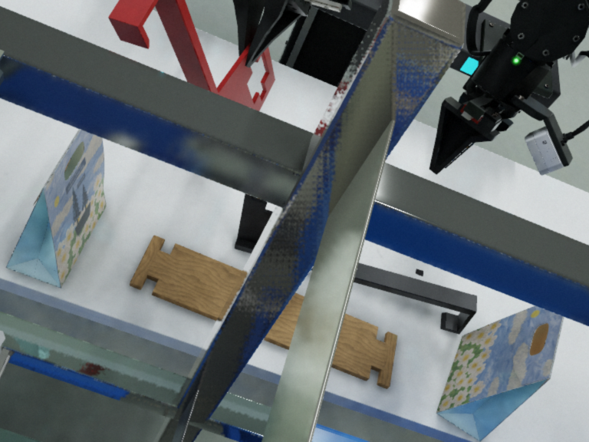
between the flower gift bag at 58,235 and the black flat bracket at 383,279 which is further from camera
black flat bracket
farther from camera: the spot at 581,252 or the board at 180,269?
board at 180,269
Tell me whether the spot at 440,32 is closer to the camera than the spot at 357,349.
Yes.
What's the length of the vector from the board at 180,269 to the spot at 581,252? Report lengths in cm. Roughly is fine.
43
